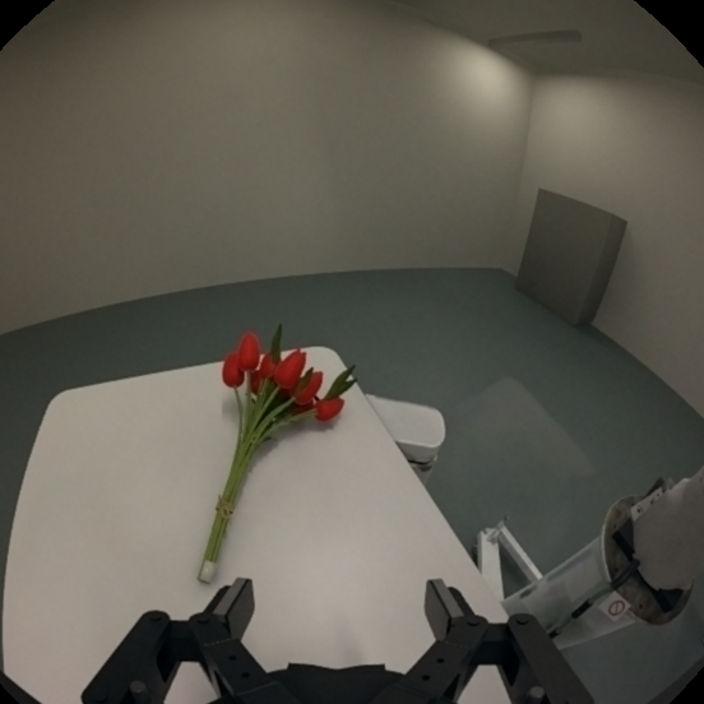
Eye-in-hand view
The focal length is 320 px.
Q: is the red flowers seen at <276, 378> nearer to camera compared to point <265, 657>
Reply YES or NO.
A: NO.
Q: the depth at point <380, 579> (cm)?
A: It's about 27.8 cm away.
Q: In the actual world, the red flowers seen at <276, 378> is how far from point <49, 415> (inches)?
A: It's about 18.1 in.
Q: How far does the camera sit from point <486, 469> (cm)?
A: Depth: 129.0 cm.
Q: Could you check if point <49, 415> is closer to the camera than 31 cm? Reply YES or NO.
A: NO.
